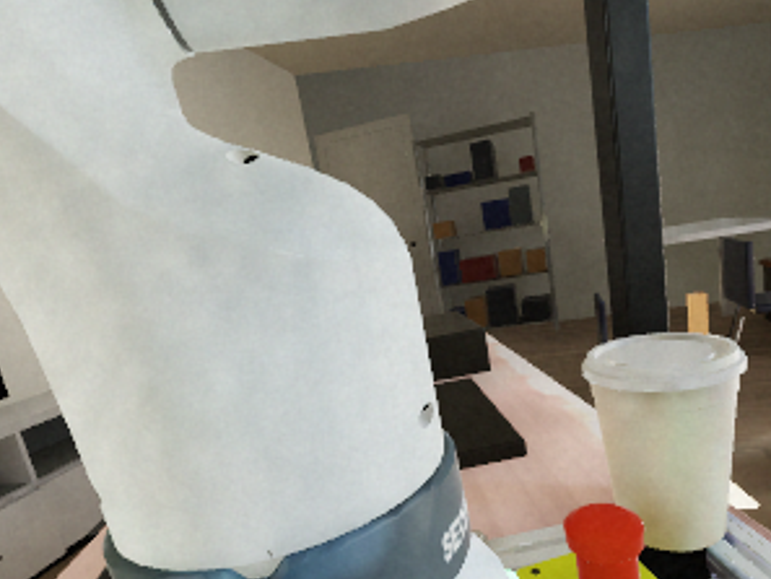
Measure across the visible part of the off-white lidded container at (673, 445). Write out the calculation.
True size ≈ 13.7 cm
Opposite edges: (664, 332), (664, 550)
Apparent size = 550 - 332 = 218 px
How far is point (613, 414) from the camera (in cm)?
29.8
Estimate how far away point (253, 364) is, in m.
0.117
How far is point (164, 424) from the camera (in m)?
0.118
